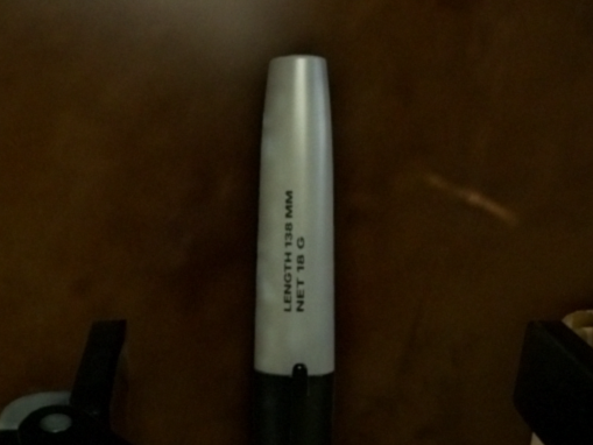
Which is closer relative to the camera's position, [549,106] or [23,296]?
[23,296]

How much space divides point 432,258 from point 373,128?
0.134ft

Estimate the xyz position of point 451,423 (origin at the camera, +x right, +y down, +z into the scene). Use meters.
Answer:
(0.046, 0.060, 0.219)

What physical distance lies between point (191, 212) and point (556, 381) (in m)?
0.104

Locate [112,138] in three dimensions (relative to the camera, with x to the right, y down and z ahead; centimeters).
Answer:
(-5.1, -2.3, 19.9)

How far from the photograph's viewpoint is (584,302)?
0.223 meters

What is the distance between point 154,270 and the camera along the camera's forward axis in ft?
0.665

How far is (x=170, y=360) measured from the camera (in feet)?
0.672

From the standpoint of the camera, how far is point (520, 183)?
218 millimetres

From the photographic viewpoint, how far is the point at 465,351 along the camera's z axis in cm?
21.8

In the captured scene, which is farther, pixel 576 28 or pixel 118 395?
pixel 576 28

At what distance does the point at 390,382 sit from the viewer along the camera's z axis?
215 millimetres

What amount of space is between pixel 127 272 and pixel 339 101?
76mm

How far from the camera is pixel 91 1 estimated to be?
0.196 metres

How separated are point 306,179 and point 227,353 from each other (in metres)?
0.056

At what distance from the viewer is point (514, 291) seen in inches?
8.64
